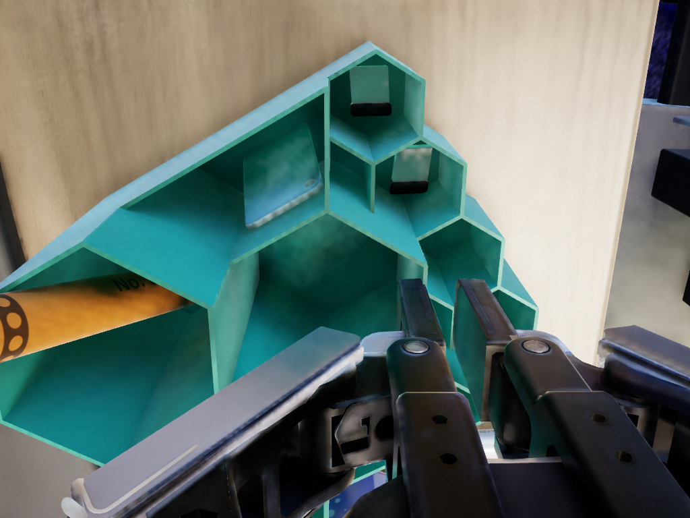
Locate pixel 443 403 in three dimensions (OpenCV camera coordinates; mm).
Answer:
(16, 23, 100)

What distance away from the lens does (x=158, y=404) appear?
0.568 feet

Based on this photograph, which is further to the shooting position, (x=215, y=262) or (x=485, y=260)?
(x=485, y=260)

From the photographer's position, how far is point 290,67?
0.656 feet

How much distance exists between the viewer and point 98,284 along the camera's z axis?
0.15 metres

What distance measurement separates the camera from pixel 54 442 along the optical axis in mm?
148

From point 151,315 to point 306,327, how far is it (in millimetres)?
56

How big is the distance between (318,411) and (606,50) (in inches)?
6.13

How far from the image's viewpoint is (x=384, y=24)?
196mm

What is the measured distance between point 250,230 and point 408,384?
0.268 feet

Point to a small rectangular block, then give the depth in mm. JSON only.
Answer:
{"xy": [374, 94], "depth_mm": 197}

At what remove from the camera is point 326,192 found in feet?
0.50

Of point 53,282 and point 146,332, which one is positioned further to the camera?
point 146,332

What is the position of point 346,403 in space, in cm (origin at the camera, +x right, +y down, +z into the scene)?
(0.0, 2.7, 11.7)

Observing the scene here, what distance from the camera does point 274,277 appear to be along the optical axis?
8.86 inches

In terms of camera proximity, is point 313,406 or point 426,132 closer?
point 313,406

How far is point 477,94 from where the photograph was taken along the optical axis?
0.20m

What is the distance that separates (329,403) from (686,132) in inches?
35.94
